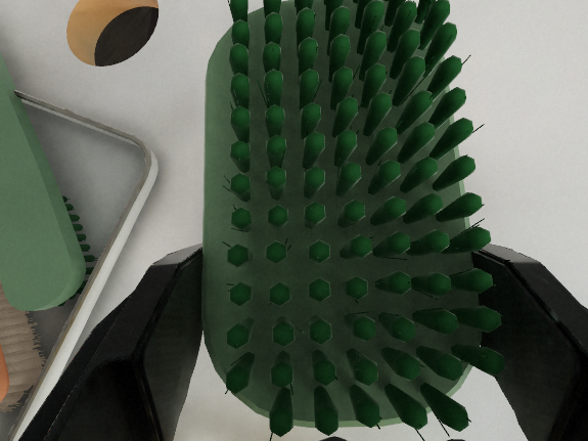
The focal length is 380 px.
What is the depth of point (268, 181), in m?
0.079
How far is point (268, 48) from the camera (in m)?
0.086
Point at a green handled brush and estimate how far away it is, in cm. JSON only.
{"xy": [27, 180], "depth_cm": 17.8}
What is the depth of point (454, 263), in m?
0.092
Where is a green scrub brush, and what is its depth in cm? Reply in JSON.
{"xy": [347, 152], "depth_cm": 8.4}
